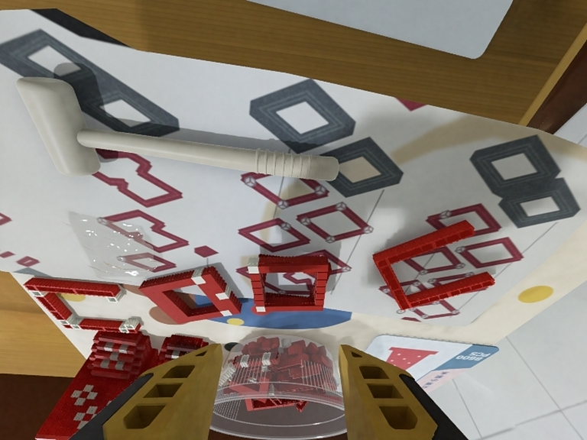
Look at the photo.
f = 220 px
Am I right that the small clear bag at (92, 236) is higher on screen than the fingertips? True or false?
true
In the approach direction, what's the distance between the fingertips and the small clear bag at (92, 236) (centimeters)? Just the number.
4.9
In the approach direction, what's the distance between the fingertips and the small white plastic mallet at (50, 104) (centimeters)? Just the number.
0.5
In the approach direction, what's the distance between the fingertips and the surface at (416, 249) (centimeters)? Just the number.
4.5
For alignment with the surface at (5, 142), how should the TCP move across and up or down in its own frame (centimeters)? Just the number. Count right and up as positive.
-15.2, 11.6
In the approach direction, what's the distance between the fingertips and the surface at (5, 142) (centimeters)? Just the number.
3.0
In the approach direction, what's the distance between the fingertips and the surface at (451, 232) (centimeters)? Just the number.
3.6
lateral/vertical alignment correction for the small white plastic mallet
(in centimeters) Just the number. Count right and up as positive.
-9.7, 12.9
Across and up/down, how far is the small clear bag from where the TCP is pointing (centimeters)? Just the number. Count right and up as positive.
-13.7, 5.3
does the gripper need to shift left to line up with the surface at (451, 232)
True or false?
false
